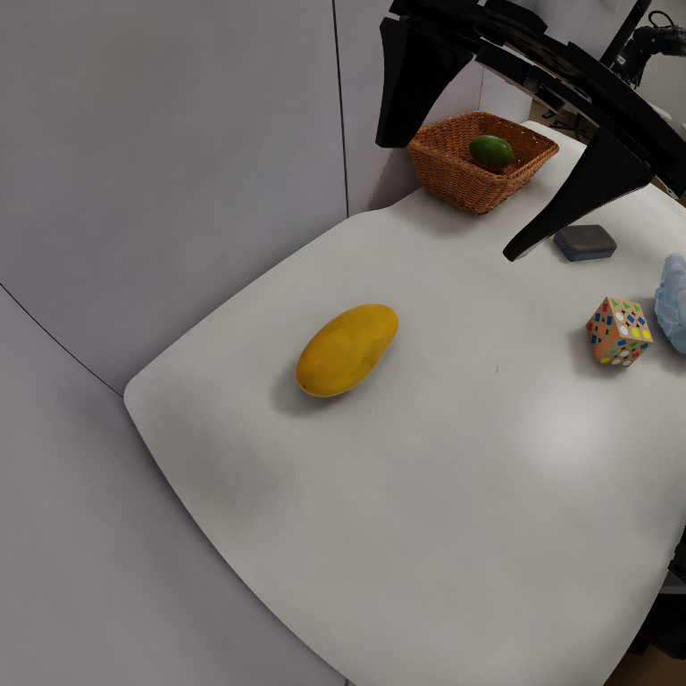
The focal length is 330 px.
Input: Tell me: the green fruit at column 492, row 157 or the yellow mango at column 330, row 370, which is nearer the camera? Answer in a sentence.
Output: The yellow mango is in front.
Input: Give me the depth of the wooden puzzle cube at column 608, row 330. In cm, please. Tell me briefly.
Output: Roughly 28.7 centimeters from the viewpoint.
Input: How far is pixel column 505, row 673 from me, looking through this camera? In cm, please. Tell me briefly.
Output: 15.6 centimeters from the camera.
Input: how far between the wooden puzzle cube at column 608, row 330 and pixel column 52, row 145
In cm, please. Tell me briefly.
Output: Roughly 54.3 centimeters in a straight line.
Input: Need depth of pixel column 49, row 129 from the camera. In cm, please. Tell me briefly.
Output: 13.9 centimeters.
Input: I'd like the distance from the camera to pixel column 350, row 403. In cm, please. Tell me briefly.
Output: Maybe 30.9 centimeters.
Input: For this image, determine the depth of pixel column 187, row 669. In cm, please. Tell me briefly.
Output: Roughly 8.4 centimeters from the viewpoint.
